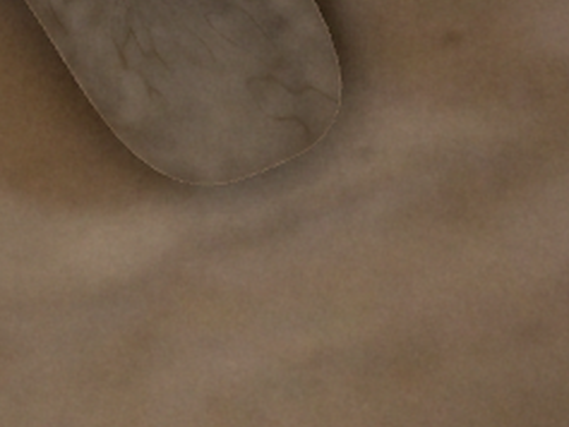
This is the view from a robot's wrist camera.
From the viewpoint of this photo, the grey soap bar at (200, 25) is 0.21 m away.
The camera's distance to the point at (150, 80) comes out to 0.22 m.
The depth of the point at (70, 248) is 0.26 m.
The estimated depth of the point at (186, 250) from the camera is 0.25 m.
